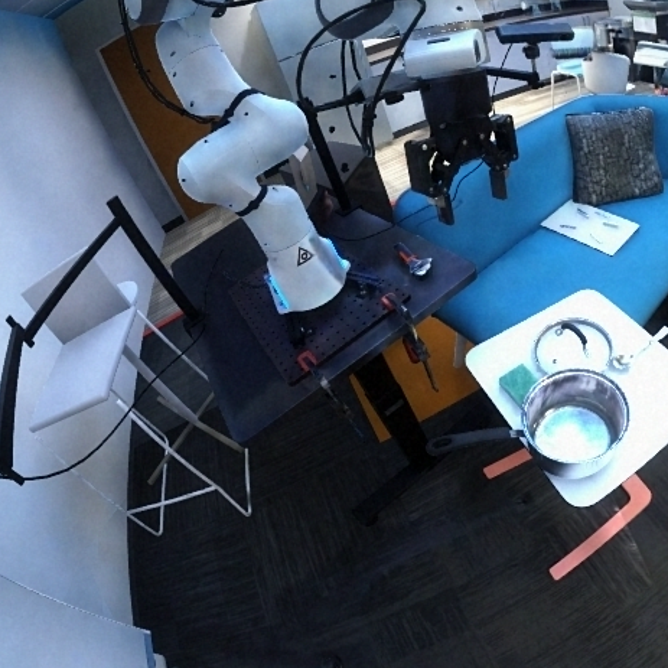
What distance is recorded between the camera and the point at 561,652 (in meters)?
0.752

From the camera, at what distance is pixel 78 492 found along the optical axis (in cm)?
147.3

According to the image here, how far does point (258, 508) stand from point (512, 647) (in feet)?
3.352

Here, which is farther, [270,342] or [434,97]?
[270,342]

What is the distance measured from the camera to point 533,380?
0.703 meters

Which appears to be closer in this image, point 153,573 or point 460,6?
point 460,6

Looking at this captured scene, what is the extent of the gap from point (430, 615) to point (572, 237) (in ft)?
4.202

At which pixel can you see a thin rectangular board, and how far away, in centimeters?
(587, 220), 117.5 centimeters

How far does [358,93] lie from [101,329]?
1294mm

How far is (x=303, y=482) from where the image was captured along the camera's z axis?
4.923 feet

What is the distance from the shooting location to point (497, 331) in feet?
3.519

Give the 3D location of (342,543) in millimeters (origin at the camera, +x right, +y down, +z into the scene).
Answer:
(7, 709, 1272)

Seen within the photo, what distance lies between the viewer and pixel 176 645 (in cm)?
117.1

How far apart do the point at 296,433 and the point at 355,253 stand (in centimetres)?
93.2

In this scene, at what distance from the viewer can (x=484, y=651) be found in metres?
0.855

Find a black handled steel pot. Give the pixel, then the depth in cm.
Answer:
(573,445), 59.6 cm

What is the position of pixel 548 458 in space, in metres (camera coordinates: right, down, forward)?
(0.314, 0.194, 0.536)

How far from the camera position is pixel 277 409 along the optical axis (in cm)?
75.4

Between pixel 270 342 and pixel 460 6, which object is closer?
pixel 460 6

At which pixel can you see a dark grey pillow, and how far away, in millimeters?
(609, 173), 1132 millimeters
